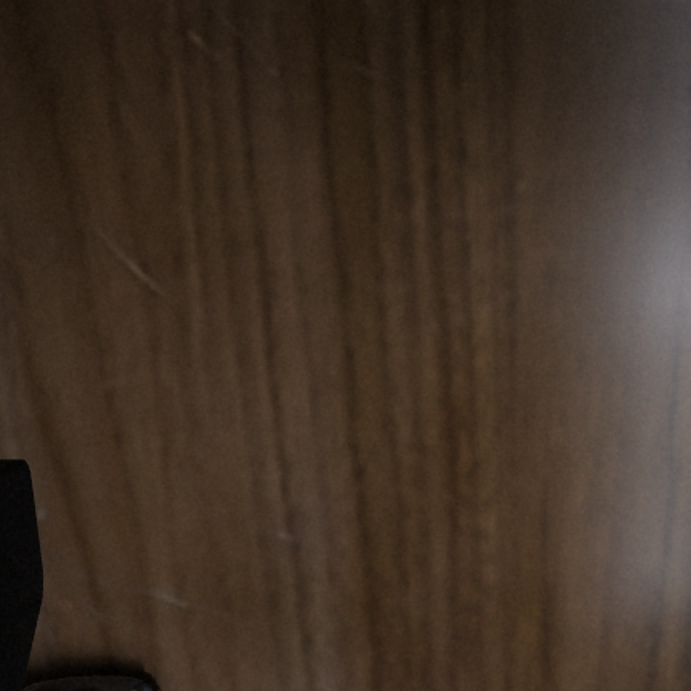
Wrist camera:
Query: To center the point at 79,666 on the gripper's axis, what sideways and vertical motion is required? Reply in plain English.
Result: Relative to where the gripper currently aims, the point at 79,666 lies 7.6 centimeters left and 10.2 centimeters down.
Query: How far must the jaws travel forward to reach the level of the point at 79,666? Reply in plain English.
Result: The point at 79,666 lies ahead of the gripper tips, along the gripper axis, by 11.3 centimeters.
Query: Please report the left/right offset of the point at 226,210 from the gripper. Reply in plain English.
Result: With respect to the gripper tips, the lateral displacement of the point at 226,210 is 4.1 centimeters left.
